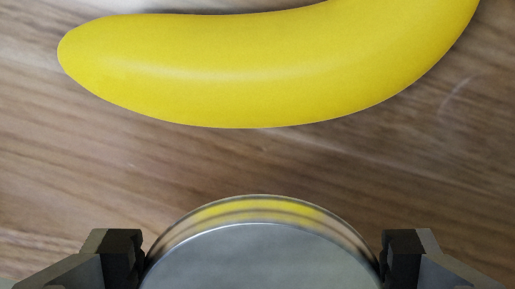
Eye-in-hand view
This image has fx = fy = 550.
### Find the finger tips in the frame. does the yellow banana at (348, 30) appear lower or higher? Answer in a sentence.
The yellow banana at (348, 30) is higher in the frame.

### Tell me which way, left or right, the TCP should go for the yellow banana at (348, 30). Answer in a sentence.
With the gripper as reference, the yellow banana at (348, 30) sits to the right.

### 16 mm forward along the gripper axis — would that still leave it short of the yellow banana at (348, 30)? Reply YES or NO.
YES.

